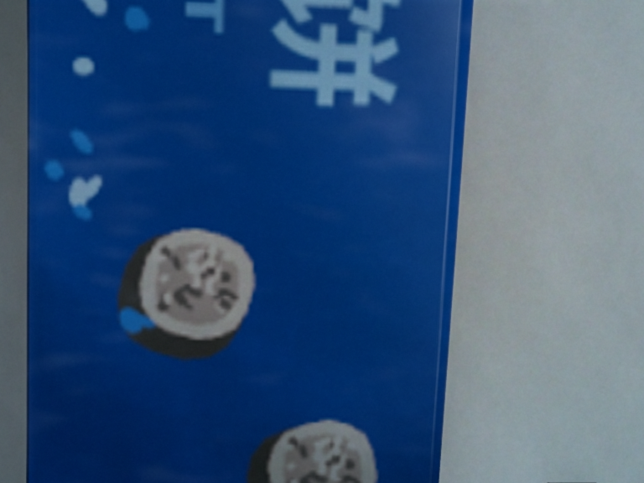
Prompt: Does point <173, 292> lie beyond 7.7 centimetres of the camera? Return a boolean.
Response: True

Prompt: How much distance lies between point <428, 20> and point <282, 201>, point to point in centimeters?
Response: 2.6

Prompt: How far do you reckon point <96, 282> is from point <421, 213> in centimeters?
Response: 3.7

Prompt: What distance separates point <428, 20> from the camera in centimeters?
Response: 11.2

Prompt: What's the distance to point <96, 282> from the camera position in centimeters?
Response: 11.5

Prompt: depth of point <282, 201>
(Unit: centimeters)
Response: 11.5

